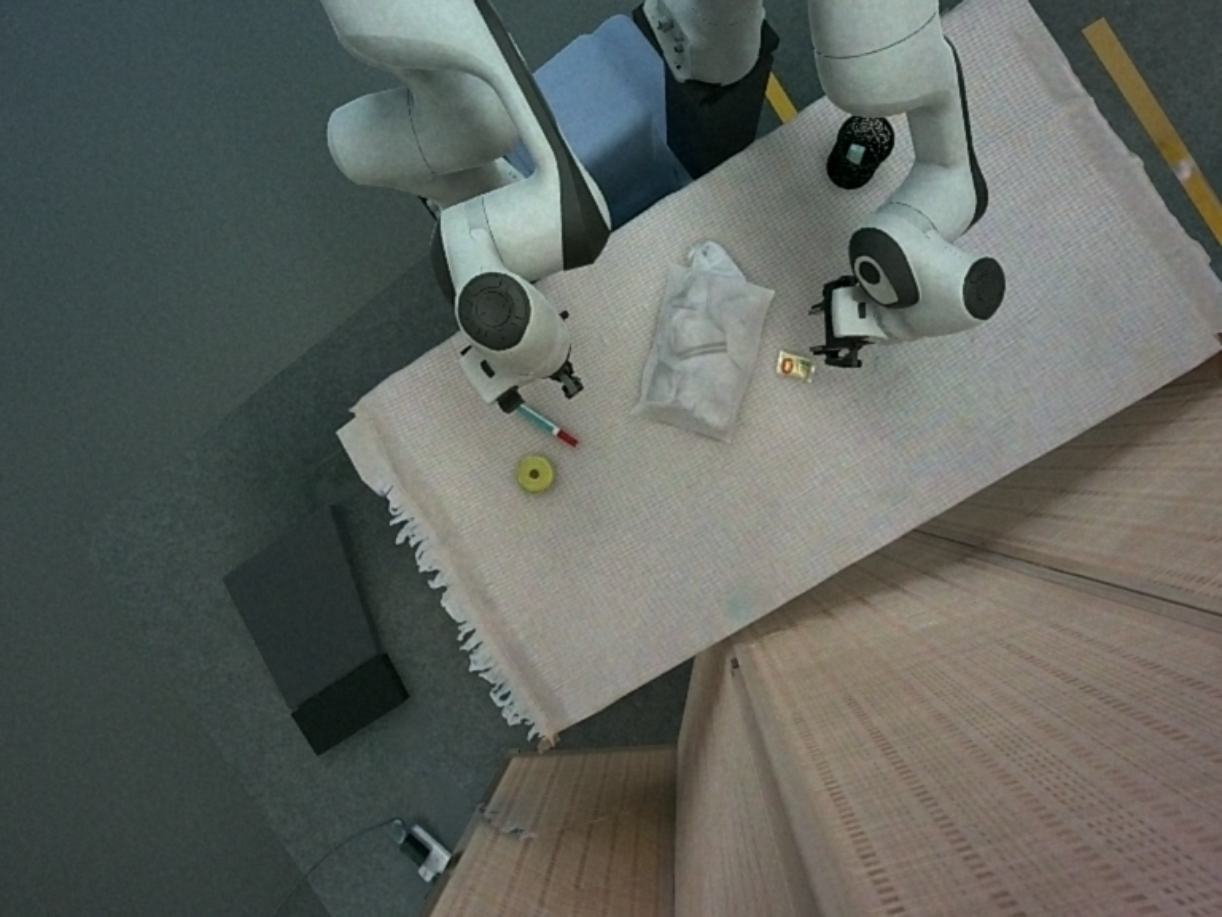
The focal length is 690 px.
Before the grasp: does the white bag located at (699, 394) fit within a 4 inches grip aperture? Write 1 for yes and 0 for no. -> 0
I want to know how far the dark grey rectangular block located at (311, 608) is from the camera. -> 79.6 inches
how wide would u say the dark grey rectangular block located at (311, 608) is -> 14.6 inches
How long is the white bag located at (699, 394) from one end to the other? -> 10.6 inches
